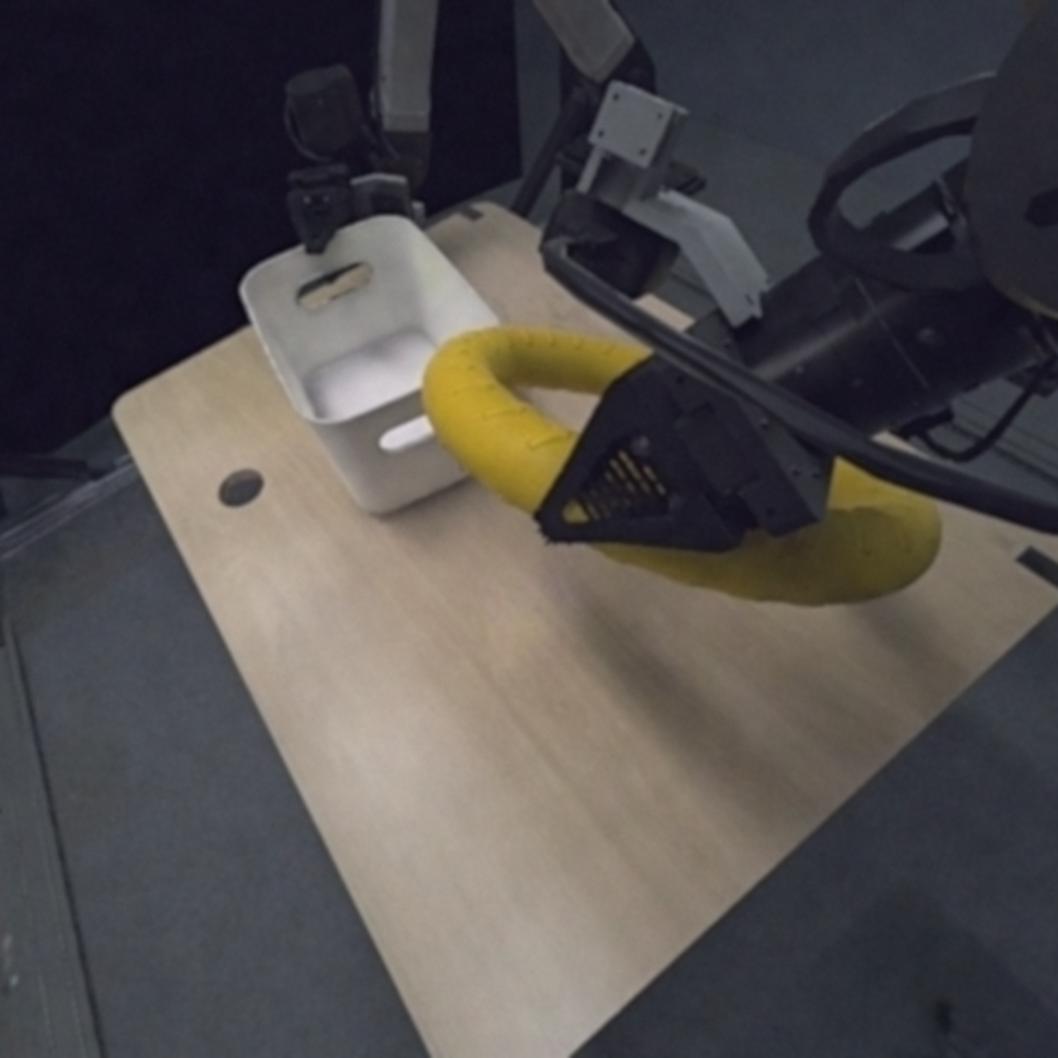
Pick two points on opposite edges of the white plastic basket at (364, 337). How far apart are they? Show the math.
Actual size ≈ 19.2 cm
Opposite edges: (293, 405), (488, 308)
Size in pixels = √((488 - 293)² + (405 - 308)²) = 218 px
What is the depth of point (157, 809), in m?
1.086
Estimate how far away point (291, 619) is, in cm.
55.1
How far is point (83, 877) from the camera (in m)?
1.042
